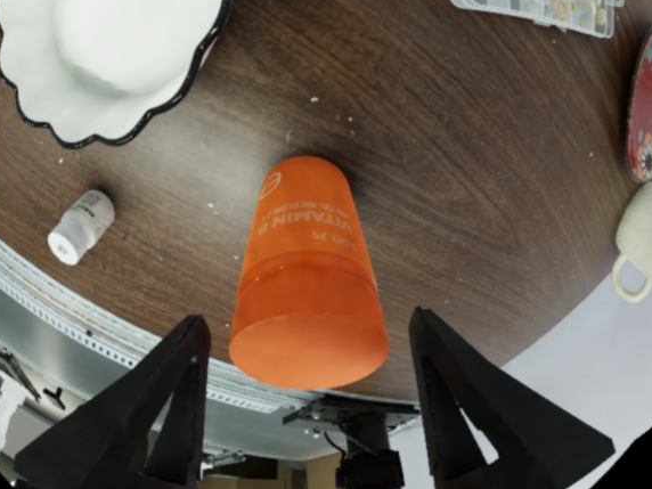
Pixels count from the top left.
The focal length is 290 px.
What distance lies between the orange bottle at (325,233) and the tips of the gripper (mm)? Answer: The orange bottle at (325,233) is 34 mm away.
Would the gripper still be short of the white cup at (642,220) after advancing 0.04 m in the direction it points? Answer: yes
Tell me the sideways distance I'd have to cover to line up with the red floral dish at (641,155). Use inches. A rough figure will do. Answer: My estimate is 13 in right.
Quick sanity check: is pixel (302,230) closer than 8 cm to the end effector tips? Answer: yes
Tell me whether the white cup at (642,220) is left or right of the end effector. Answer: I'd say right.
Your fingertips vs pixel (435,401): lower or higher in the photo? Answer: In the photo, the fingertips appear higher than pixel (435,401).
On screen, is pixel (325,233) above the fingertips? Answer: Yes.
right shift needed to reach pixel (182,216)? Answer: no
